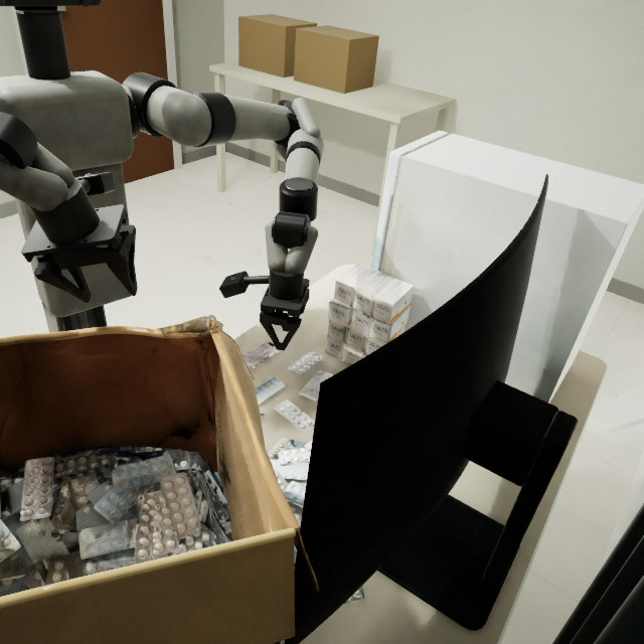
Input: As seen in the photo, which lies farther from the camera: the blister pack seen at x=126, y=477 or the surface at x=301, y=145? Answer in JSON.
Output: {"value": "surface at x=301, y=145"}
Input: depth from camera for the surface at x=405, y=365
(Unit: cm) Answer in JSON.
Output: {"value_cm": 47.1}
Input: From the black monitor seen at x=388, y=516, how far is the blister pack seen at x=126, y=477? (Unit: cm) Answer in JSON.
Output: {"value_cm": 34.9}
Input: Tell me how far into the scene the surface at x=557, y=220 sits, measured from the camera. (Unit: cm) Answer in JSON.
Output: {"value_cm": 86.6}
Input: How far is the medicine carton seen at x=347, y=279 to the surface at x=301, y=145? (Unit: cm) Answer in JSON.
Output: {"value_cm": 26.0}
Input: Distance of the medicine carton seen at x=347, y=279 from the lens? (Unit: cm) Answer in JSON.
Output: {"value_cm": 106.0}
